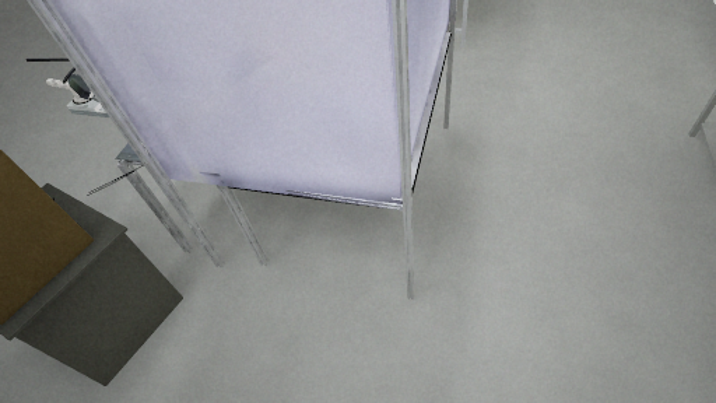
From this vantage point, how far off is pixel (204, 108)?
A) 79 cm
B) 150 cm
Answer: B
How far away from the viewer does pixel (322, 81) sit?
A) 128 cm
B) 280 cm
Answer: A
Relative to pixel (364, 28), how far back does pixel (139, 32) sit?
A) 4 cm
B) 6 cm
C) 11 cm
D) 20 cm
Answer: D
